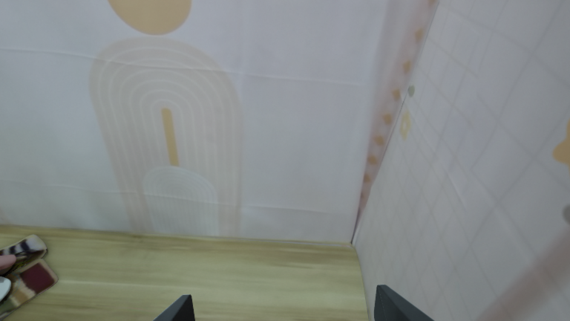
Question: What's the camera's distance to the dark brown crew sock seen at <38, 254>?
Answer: 66.7 cm

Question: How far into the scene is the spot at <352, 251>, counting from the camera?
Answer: 72.3 cm

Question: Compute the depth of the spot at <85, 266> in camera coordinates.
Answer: 65.9 cm

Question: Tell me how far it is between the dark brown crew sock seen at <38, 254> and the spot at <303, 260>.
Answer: 57.8 cm

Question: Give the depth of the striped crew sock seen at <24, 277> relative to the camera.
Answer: 62.8 cm

